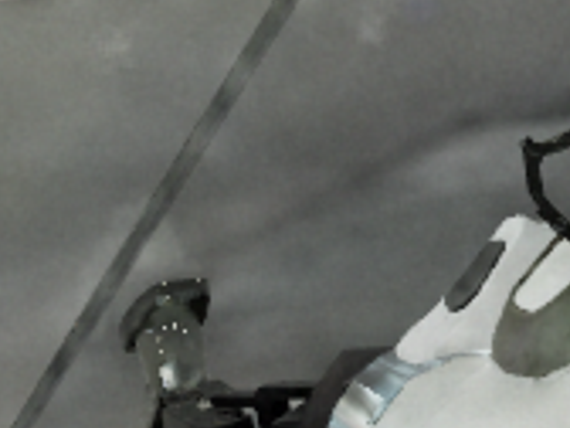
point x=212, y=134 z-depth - 128 cm
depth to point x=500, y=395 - 109 cm
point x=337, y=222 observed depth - 139 cm
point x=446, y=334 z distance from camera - 116 cm
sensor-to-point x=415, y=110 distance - 130 cm
